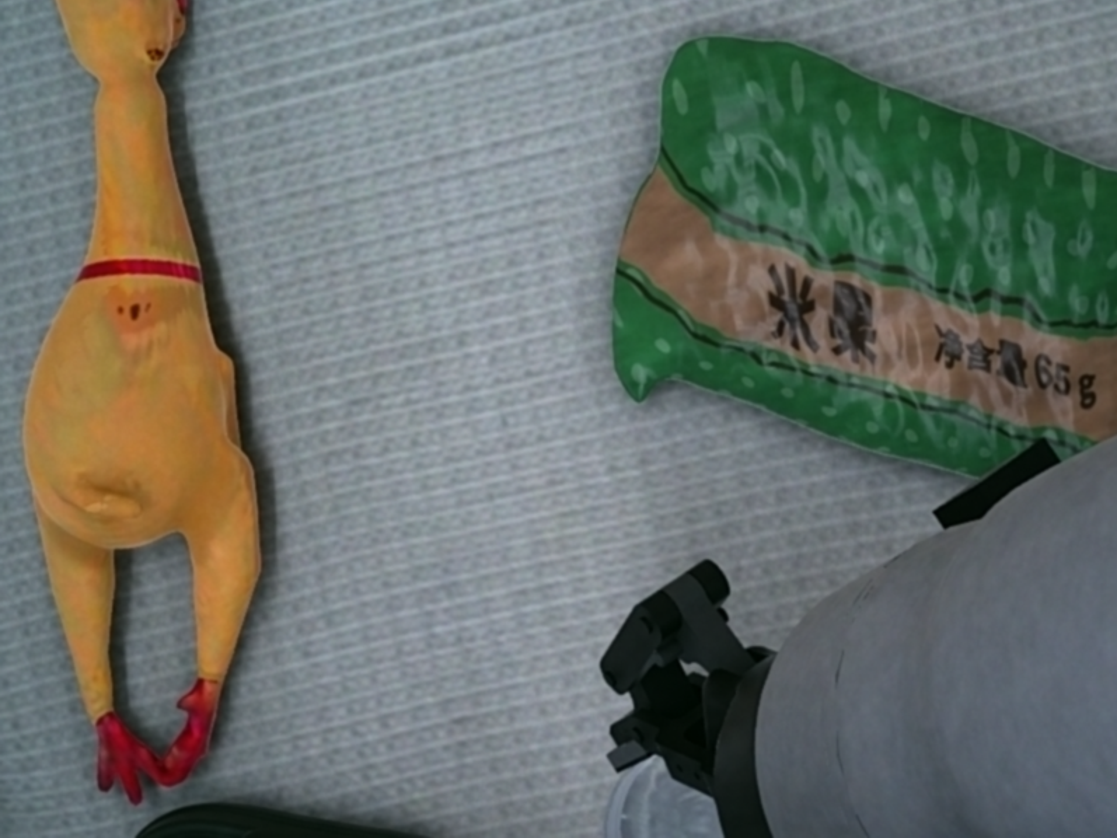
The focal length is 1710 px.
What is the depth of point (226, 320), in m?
0.659
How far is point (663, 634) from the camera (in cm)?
45.4
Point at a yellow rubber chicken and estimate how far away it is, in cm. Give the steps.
Pixel: (114, 458)
Endpoints: (31, 381), (223, 354)
Size in the image = √((223 − 31)² + (381 − 354)²) = 194 px
Actual size ≈ 6.7 cm
Depth = focal length × actual size ÷ size in the image = 1710 × 6.7 ÷ 194 = 59.1 cm
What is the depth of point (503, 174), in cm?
65.5
